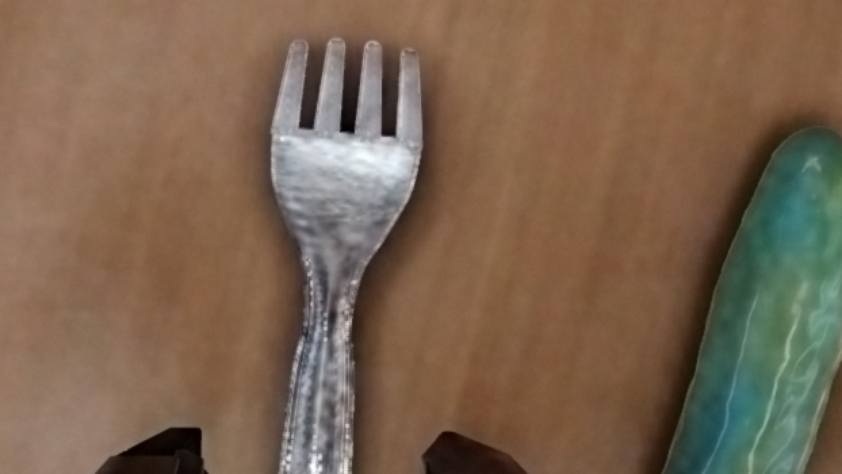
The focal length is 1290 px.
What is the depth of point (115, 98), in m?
0.191
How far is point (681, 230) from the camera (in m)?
0.192
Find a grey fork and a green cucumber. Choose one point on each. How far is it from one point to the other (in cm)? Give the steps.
Grey fork: pixel (313, 184), depth ≈ 18.4 cm
Green cucumber: pixel (764, 443), depth ≈ 17.5 cm
Difference across the image ≈ 7.0 cm
Depth difference = 18.4 - 17.5 = 0.9 cm
Straight-line distance = sqrt(difference across the image^2 + depth difference^2) = sqrt(7.0^2 + 0.9^2) = 7.1 cm
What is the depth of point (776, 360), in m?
0.174
